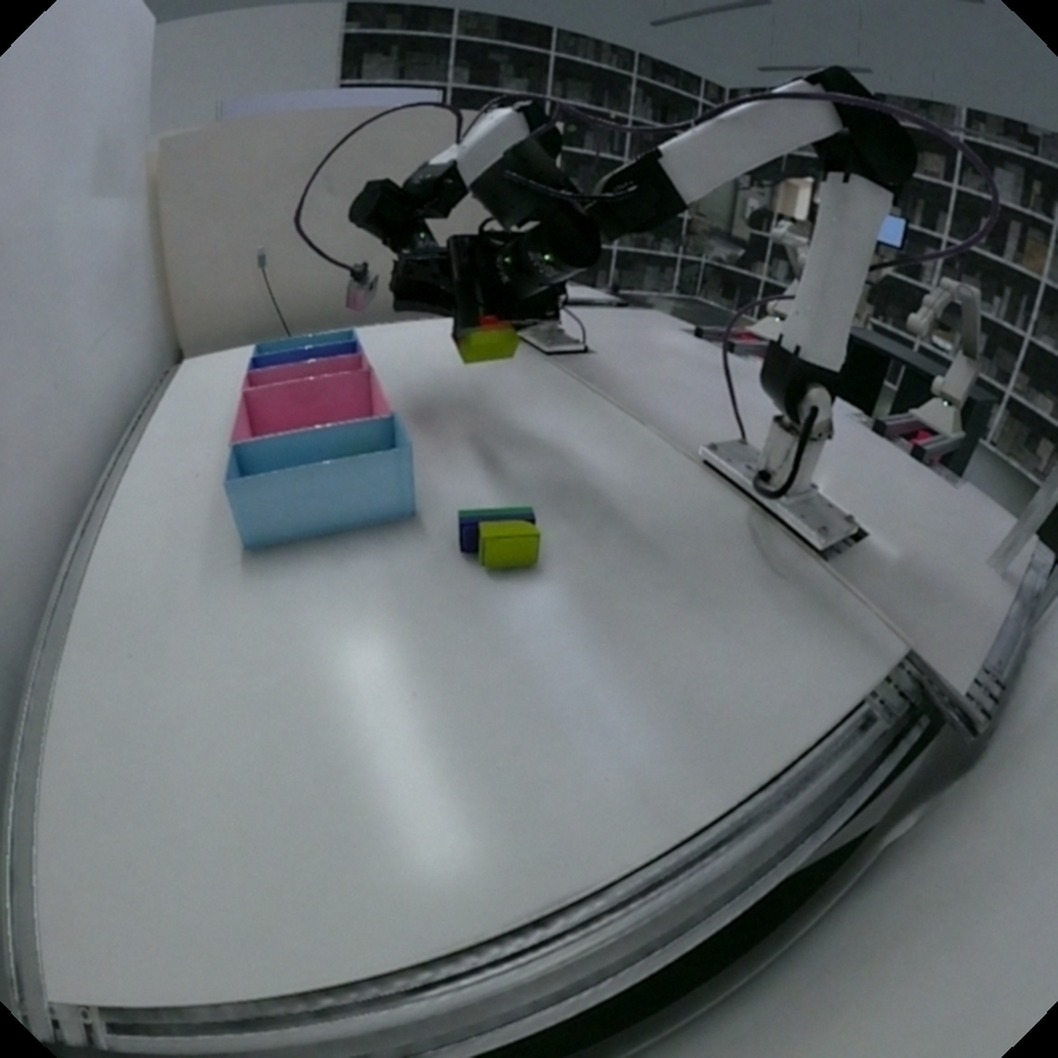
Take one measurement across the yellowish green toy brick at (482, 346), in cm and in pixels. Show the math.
Actual size ~ 7.1 cm
Endpoints: (458, 350), (520, 341)
Apparent size = sqrt((520 - 458)**2 + (350 - 341)**2) = 63 px
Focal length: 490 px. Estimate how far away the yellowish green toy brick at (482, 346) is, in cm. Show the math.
Distance = focal length * actual size / apparent size = 490 * 7.1 / 63 = 55.2 cm
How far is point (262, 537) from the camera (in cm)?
39.1
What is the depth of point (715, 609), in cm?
38.0
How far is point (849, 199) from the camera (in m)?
0.300
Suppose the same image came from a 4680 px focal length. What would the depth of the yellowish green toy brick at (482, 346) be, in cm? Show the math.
Distance = focal length * actual size / apparent size = 4680 * 7.1 / 63 = 527.4 cm
